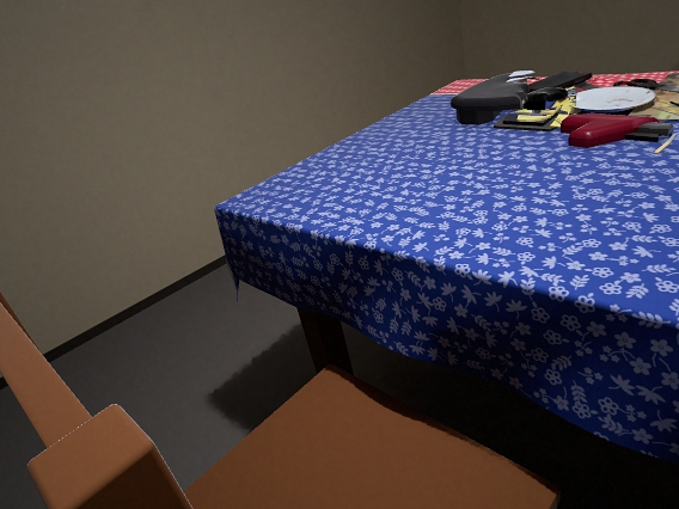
Distance of the white saucer @ x=594, y=97 from camera < 38cm?
Options: No | Yes
No
the depth at the scissors @ x=648, y=81?
Options: 96.3cm | 191.6cm
96.3cm
What's the depth of pixel x=249, y=470 in this frame?
Options: 48.3cm | 150.3cm | 70.5cm | 102.9cm
70.5cm
Say the depth of pixel x=139, y=36.
Options: 316.9cm | 100.6cm | 178.6cm
178.6cm
What is the distance between the camera and pixel x=184, y=184?
Options: 74.9cm | 204.6cm | 45.3cm | 123.8cm
204.6cm
